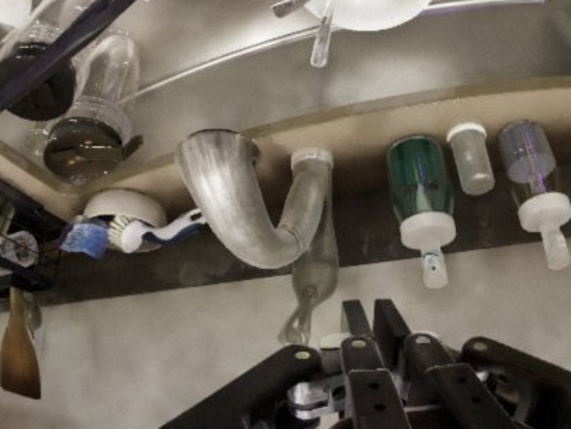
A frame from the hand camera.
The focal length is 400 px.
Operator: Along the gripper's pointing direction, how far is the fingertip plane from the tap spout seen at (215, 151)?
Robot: 2.5 inches from the fingertips.
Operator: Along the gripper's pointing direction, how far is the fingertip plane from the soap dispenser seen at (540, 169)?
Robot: 7.9 inches from the fingertips.
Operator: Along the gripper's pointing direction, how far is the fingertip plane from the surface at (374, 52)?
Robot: 13.2 inches from the fingertips.
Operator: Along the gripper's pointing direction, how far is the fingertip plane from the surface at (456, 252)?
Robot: 11.4 inches from the fingertips.
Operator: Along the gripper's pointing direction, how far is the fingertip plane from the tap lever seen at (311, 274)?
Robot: 8.2 inches from the fingertips.
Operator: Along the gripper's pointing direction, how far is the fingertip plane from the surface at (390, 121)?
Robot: 10.6 inches from the fingertips.
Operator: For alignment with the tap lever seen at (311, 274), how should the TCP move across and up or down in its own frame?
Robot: Move 0.5 inches to the left and 1.9 inches down.
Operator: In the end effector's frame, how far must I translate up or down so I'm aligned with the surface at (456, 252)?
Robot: For the arm to point straight at the surface at (456, 252), its up/down shift in gripper coordinates is 1.8 inches down.
